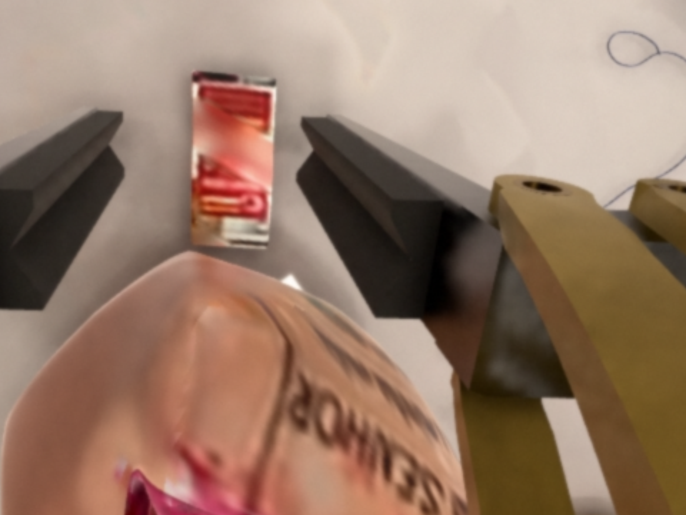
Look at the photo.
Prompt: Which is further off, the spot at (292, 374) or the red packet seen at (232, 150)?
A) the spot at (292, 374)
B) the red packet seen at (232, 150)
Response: B

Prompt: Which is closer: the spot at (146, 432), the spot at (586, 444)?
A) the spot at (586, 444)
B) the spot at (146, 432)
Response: B

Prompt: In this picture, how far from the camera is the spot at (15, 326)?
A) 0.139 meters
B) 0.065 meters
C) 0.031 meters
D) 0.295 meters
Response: A

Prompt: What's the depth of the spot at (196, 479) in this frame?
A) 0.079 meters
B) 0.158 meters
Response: A

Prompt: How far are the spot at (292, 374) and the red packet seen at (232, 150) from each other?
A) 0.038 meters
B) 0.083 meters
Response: B

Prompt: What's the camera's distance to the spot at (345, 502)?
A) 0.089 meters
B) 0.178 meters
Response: A

